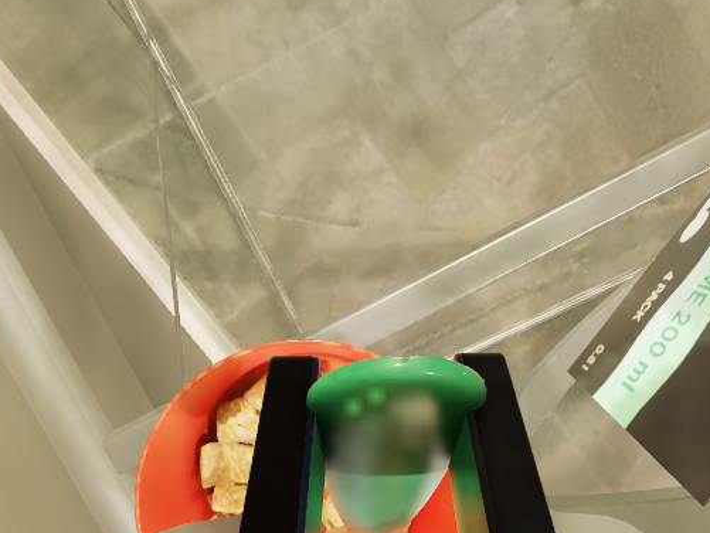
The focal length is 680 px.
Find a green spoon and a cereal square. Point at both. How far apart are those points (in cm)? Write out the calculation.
Green spoon: pixel (415, 413), depth ≈ 8.3 cm
Cereal square: pixel (244, 427), depth ≈ 26.6 cm
Offset in the image plane ≈ 6.5 cm
Depth offset = 26.6 − 8.3 = 18.3 cm
Total distance = √(offset in the image plane² + depth offset²) = √(6.5² + 18.3²) = 19.4 cm
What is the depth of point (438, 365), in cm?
7.7
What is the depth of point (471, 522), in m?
0.083
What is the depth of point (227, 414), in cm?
26.5
